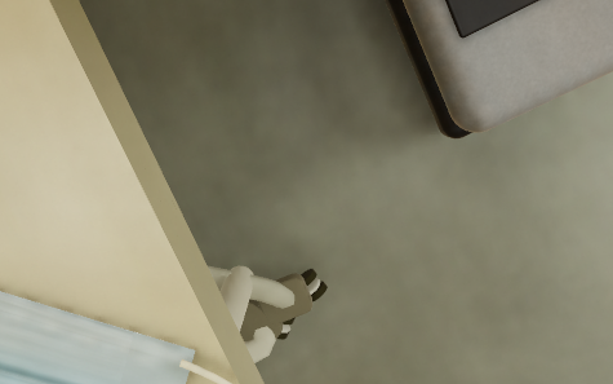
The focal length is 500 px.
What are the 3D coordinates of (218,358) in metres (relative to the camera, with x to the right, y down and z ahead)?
(-0.031, 0.059, 0.173)

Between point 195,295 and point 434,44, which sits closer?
point 195,295

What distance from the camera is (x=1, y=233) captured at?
0.165m

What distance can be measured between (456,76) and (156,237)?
0.619 metres

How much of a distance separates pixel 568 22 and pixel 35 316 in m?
0.728

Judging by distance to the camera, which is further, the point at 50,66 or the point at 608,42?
the point at 608,42

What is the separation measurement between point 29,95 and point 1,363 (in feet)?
0.306

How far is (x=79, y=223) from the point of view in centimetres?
16.4

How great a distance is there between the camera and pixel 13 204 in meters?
0.163

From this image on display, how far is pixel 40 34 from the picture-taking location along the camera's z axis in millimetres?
153

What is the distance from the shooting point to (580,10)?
67.6 cm

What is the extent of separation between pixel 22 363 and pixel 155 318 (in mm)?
49

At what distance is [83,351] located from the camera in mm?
170

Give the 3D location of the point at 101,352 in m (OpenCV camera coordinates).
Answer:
(-0.071, 0.056, 0.170)

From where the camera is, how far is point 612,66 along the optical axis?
700 mm

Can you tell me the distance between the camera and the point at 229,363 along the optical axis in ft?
0.568

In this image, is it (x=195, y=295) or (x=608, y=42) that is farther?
(x=608, y=42)

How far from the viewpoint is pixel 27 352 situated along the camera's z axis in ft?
0.556

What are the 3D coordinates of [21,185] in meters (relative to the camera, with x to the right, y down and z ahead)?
(-0.093, -0.002, 0.162)

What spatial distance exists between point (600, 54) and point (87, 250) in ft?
2.405

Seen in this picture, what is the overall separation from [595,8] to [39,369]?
2.492 feet
